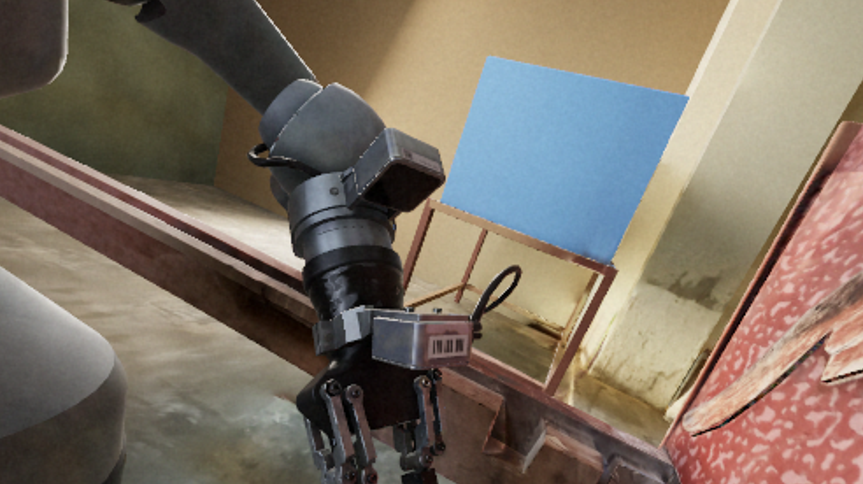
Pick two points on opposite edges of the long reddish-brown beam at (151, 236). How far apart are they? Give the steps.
Actual size ≈ 10.9 cm
Endpoints: (131, 271), (168, 207)
Apparent size = √((168 − 131)² + (271 − 207)²) = 74 px
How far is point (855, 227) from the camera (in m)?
0.24
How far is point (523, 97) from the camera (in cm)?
111.9
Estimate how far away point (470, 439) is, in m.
0.35
